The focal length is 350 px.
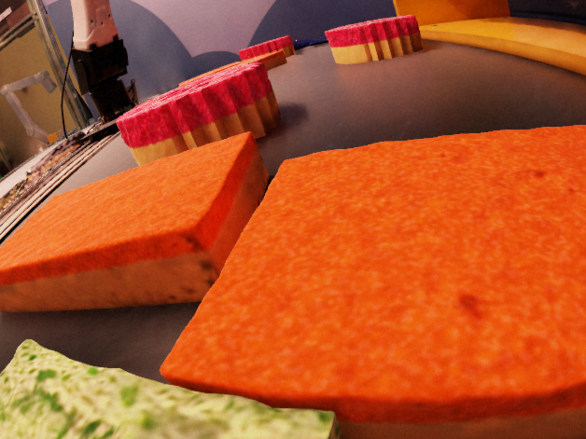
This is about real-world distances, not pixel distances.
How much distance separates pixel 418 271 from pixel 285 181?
0.146 ft

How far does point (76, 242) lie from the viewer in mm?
86

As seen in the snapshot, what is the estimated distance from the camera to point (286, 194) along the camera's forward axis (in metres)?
0.076

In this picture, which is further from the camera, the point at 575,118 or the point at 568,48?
the point at 568,48

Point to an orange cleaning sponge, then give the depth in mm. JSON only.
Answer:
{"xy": [138, 220], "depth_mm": 86}

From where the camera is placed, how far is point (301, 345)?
1.57 inches

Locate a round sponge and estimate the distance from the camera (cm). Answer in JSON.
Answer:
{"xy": [344, 46], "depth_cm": 32.0}

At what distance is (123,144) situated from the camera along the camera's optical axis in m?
0.327

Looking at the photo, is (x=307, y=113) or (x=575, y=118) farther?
(x=307, y=113)

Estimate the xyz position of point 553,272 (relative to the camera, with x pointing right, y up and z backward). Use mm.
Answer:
(35, -6, -37)

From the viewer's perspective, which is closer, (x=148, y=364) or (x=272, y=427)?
(x=272, y=427)

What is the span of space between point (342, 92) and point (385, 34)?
12.3cm

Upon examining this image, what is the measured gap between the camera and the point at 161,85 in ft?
2.676

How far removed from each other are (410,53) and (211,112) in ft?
0.790

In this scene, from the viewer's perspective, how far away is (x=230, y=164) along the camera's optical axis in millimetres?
102

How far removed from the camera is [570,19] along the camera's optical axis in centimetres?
37.4

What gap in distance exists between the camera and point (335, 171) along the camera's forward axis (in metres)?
0.079

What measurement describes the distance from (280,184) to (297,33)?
818 millimetres

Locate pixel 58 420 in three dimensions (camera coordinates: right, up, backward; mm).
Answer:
(-33, -30, -36)
